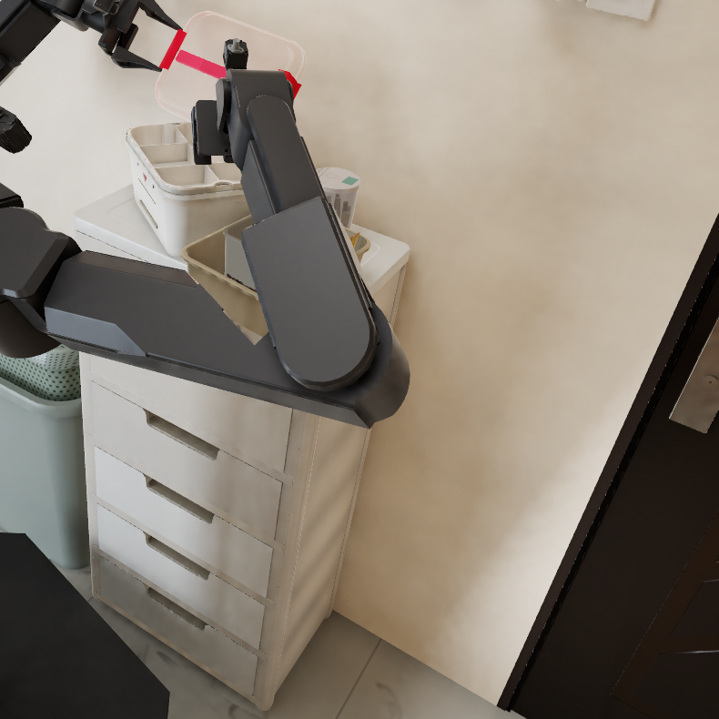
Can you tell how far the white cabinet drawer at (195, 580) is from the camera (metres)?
Around 1.58m
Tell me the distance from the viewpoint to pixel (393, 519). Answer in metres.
Around 1.68m
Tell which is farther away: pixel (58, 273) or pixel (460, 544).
Pixel (460, 544)
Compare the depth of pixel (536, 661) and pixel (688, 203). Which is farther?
Pixel (536, 661)
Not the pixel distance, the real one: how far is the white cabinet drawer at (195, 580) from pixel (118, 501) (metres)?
Around 0.22m
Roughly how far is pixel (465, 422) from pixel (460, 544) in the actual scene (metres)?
Around 0.30m
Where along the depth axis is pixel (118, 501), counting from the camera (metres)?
Around 1.58m
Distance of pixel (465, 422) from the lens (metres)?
Around 1.46m
